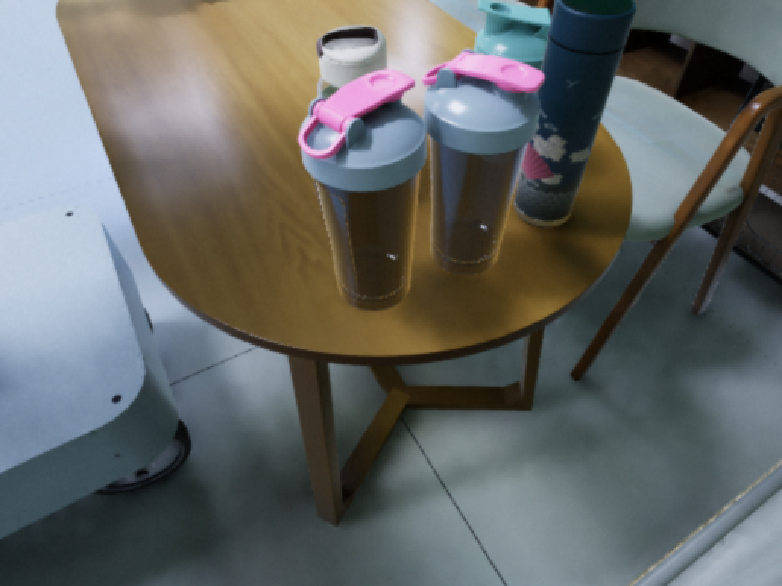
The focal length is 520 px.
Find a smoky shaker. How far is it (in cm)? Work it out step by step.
Position in the image: (384, 249)
Edge pixels: (328, 245), (414, 239)
Size in pixels = √((414 − 328)² + (245 − 239)²) = 86 px
True size ≈ 7.4 cm
Depth = focal length × true size / size in pixels = 520 × 7.4 / 86 = 44.7 cm
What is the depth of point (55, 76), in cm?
191.6
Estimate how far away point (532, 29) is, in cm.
54.1
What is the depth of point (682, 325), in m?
1.246
